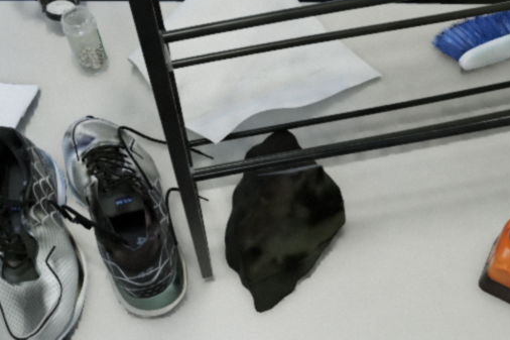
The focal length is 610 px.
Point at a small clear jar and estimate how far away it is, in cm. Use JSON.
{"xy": [86, 59], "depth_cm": 89.7}
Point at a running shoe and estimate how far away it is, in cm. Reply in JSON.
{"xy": [94, 168], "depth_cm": 73.2}
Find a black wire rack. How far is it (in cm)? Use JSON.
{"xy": [163, 73], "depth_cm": 42.3}
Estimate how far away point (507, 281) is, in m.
0.65
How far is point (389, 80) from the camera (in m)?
0.88
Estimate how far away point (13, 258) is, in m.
0.69
